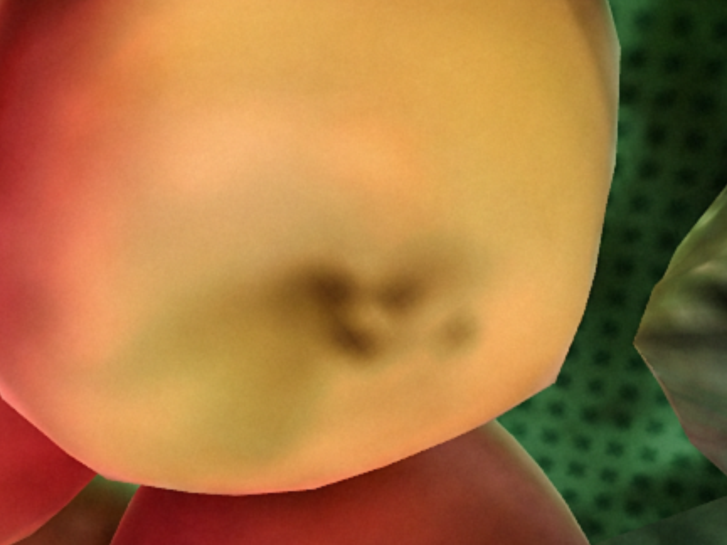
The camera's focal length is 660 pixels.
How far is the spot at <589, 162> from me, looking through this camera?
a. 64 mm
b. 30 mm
a
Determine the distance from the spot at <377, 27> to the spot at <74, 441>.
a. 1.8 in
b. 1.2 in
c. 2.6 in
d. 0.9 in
a
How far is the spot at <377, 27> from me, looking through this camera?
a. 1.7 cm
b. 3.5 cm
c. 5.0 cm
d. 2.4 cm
c
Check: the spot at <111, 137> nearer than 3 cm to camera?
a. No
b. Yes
a
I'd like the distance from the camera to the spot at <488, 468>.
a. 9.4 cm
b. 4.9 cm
a
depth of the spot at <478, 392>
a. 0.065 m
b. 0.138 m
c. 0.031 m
a
